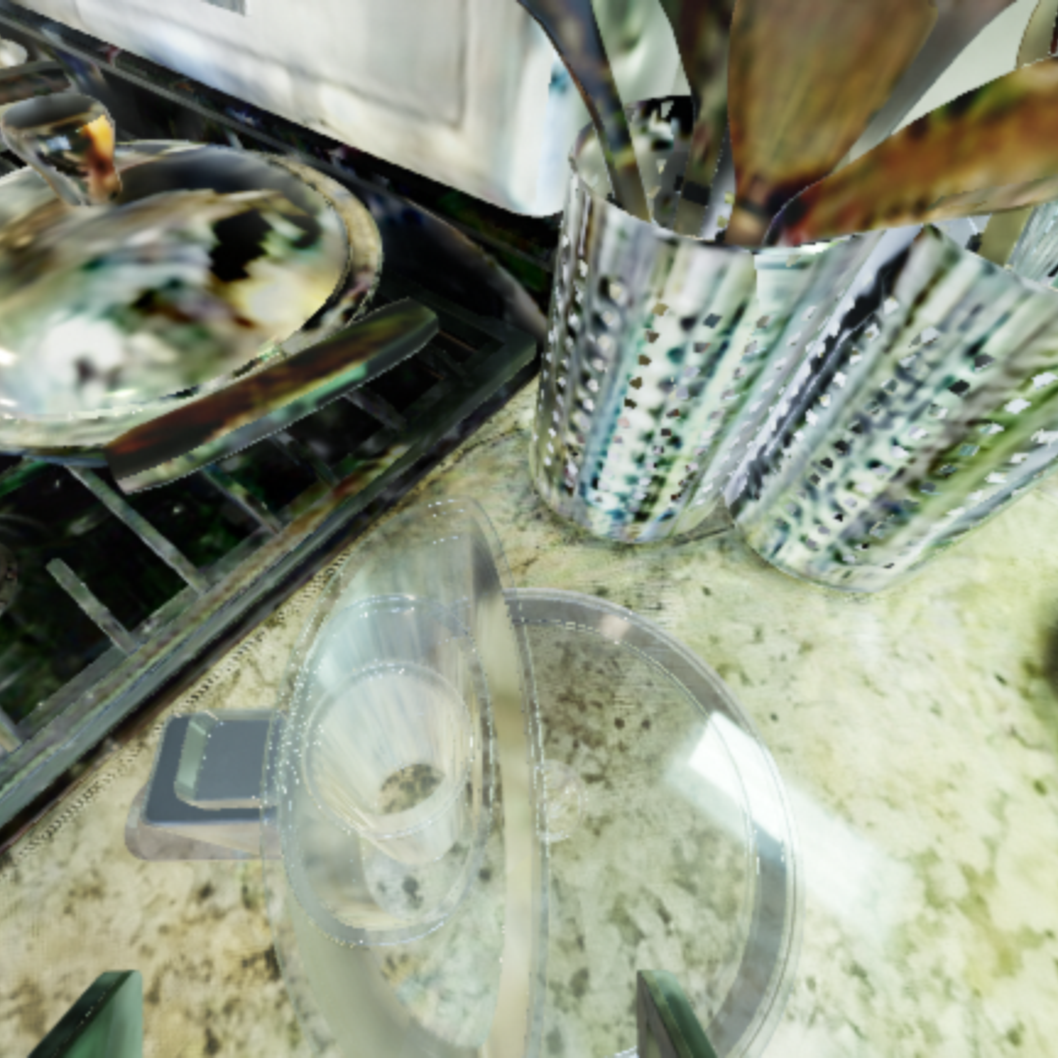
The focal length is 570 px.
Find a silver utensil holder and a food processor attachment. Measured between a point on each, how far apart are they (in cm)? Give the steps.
Silver utensil holder: pixel (811, 287), depth: about 19.9 cm
Food processor attachment: pixel (358, 740), depth: about 17.3 cm
Difference across the image: about 21.2 cm
Depth difference = 19.9 - 17.3 = 2.6 cm
Distance = sqrt(difference across the image^2 + depth difference^2) = sqrt(21.2^2 + 2.6^2) = 21.4 cm
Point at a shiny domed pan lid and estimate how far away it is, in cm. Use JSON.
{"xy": [113, 334], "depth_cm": 25.5}
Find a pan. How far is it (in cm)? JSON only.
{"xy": [251, 397], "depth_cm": 21.4}
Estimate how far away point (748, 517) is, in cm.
32.4
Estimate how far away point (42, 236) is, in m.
0.275
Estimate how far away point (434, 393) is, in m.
0.377
